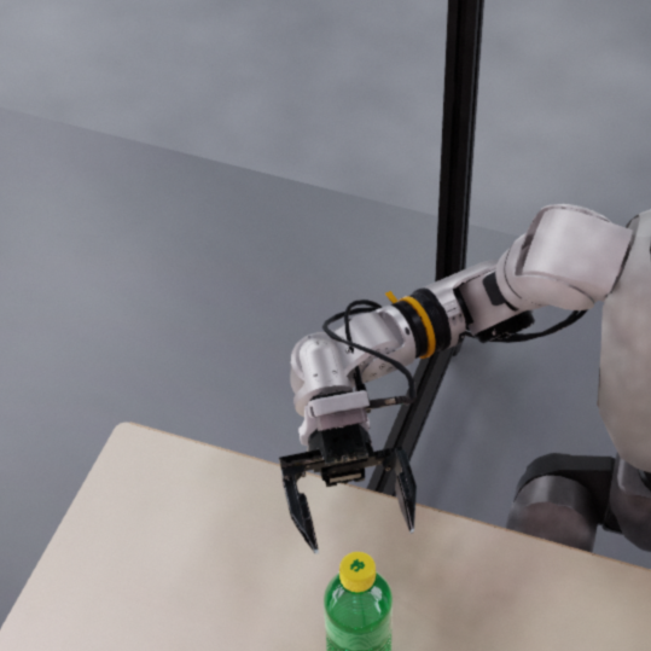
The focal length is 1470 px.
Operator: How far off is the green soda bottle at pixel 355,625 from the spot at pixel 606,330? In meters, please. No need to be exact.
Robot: 0.3
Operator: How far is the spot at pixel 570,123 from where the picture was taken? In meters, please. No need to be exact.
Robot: 2.9
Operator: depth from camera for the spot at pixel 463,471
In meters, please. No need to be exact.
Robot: 2.4
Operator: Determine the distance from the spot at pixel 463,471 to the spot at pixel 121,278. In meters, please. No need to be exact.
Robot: 0.7
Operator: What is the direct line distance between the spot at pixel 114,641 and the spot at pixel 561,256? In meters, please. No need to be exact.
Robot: 0.5
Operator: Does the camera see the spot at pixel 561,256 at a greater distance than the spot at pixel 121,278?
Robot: No
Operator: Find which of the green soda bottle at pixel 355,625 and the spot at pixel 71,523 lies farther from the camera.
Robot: spot at pixel 71,523
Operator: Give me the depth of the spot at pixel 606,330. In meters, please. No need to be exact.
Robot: 1.2
